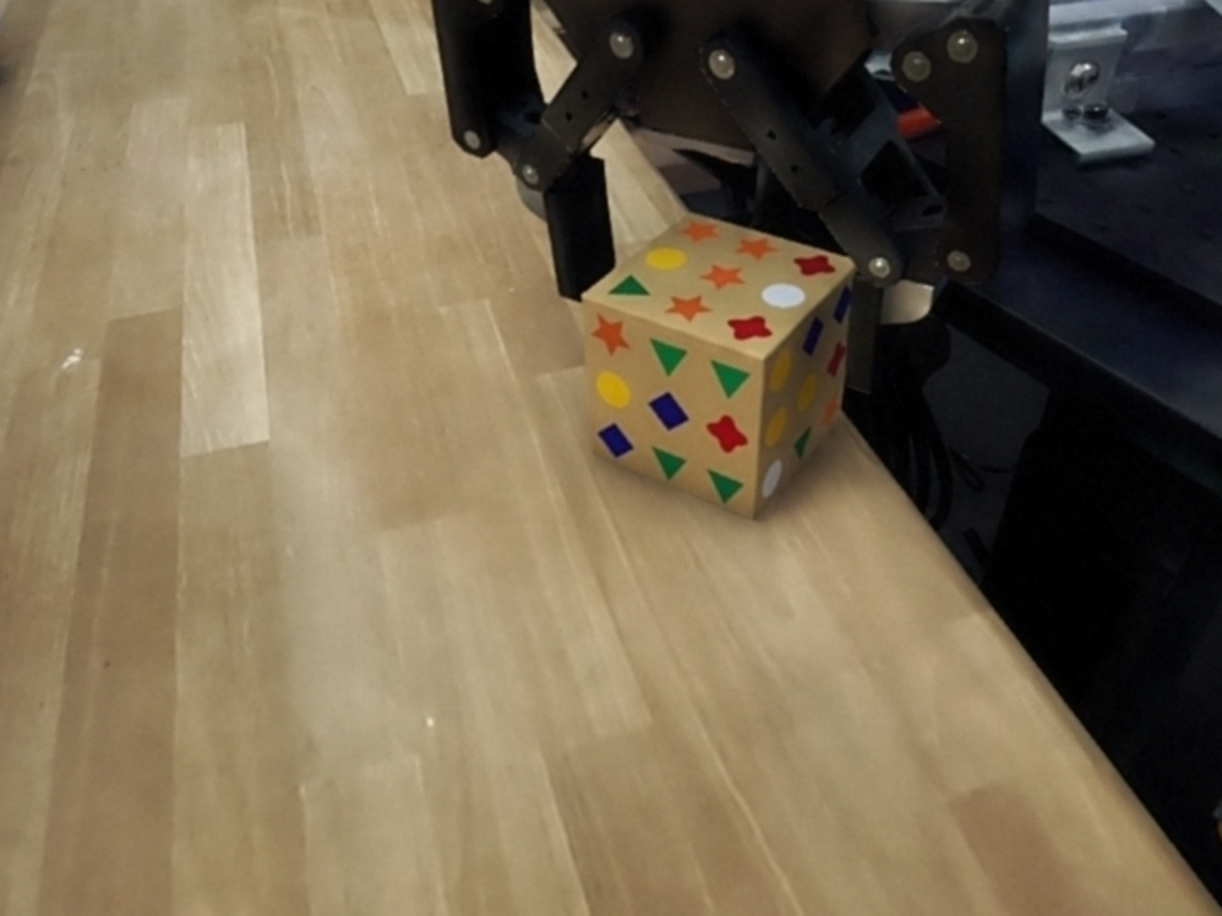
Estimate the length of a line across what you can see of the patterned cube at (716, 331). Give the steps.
True size: about 7.9 cm
Edge pixels: (672, 487), (747, 228)
Size in the image = sqrt((747 - 672)^2 + (487 - 228)^2) = 270 px
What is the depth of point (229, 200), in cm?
45.4
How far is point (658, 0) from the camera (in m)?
0.23
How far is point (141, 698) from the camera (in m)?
0.26
